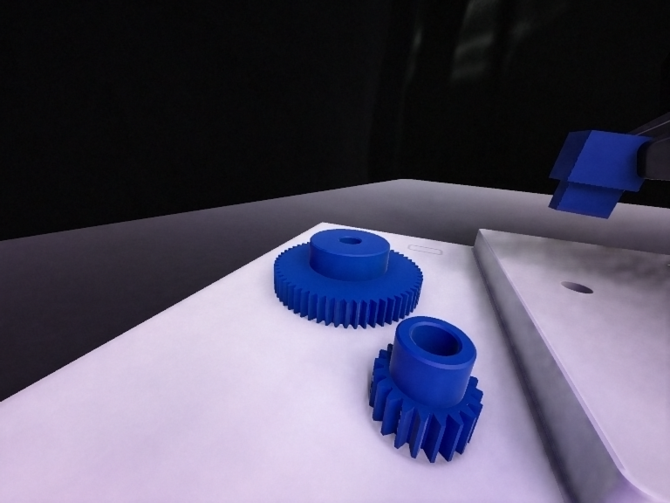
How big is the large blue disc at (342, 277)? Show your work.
Physical size ≈ 5.6 cm
Endpoints: (274, 271), (421, 285)
Apparent size = √((421 − 274)² + (285 − 271)²) = 148 px
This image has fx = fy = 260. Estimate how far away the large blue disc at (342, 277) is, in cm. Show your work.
Depth = focal length × physical size / apparent size = 260 × 5.6 / 148 = 9.8 cm
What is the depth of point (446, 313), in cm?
9.7
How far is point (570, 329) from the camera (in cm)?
6.9
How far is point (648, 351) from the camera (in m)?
0.063
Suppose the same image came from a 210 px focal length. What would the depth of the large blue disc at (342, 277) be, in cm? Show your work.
Depth = focal length × physical size / apparent size = 210 × 5.6 / 148 = 7.9 cm
